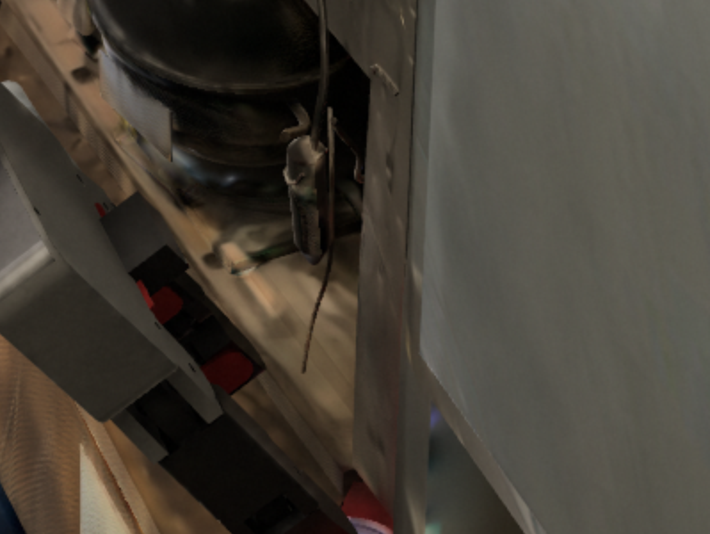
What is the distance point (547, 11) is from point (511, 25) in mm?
38

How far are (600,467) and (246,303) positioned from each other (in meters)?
0.693

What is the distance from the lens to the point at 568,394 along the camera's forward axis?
5.912 feet

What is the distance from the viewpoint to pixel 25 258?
6.495 feet

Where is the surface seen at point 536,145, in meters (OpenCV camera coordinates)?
(0.071, -0.048, 1.764)

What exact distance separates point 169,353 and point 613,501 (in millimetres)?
330

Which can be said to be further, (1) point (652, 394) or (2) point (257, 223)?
(2) point (257, 223)

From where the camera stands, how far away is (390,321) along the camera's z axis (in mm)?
2252

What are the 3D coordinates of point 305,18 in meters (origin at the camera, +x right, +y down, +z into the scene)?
(-0.027, -0.134, 2.415)

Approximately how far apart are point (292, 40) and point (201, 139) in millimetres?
91

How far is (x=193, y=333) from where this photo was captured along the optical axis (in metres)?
2.253

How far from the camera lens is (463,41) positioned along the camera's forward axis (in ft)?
5.924

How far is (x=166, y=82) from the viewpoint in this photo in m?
2.450

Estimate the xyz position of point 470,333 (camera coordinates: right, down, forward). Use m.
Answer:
(0.049, 0.028, 1.885)

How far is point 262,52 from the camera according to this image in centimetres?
241.7

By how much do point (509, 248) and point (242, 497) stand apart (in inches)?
13.86

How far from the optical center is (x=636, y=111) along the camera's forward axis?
65.60 inches

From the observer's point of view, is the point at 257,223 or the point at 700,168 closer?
the point at 700,168

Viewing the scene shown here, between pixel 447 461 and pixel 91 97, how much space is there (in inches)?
23.48

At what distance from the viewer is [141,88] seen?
247.4 centimetres
